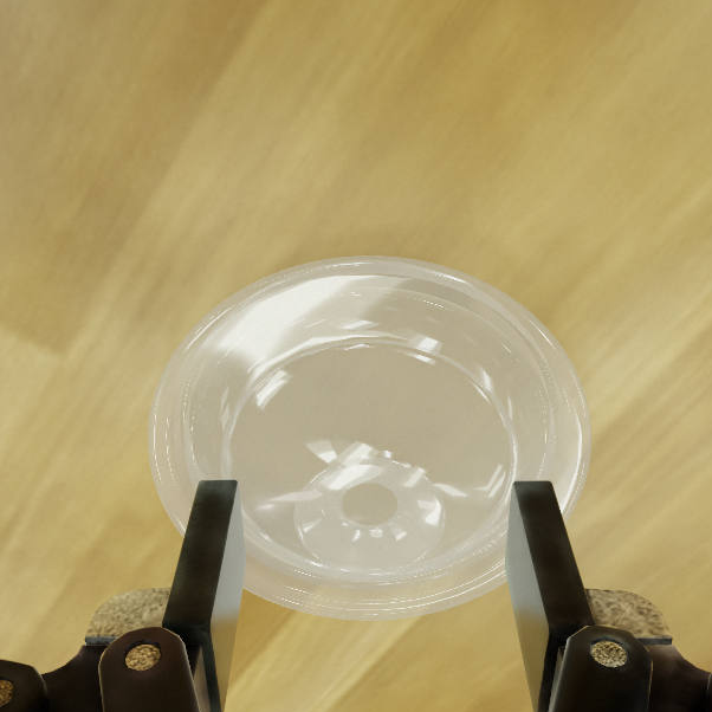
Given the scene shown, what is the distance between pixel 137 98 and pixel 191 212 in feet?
0.075

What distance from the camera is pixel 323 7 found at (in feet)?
0.507

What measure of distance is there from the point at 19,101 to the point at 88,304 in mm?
41

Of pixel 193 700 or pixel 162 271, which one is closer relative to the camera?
pixel 193 700

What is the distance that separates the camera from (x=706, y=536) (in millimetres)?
212

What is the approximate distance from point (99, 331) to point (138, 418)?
0.88 inches

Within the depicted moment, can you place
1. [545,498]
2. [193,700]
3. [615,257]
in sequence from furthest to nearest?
[615,257] → [545,498] → [193,700]

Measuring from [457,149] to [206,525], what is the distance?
0.082 meters

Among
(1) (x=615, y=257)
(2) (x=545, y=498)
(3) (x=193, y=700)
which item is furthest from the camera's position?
(1) (x=615, y=257)

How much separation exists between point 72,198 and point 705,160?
12.0cm

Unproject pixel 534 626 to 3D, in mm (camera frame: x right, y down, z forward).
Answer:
(29, 43, 141)

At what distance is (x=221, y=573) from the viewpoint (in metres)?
0.143

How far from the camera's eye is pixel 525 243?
175 millimetres

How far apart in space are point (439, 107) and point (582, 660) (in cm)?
9.8

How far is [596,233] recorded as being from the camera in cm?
17.4

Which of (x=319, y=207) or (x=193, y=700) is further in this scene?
(x=319, y=207)

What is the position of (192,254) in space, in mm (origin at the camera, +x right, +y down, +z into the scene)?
(-33, -20, 178)

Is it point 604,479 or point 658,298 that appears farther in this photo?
point 604,479

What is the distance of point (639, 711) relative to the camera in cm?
11.2

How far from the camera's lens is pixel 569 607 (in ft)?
0.437

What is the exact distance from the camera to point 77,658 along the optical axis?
5.09 inches

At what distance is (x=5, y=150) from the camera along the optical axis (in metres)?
0.168

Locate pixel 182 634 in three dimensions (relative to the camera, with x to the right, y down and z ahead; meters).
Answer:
(-0.026, 0.042, 0.132)
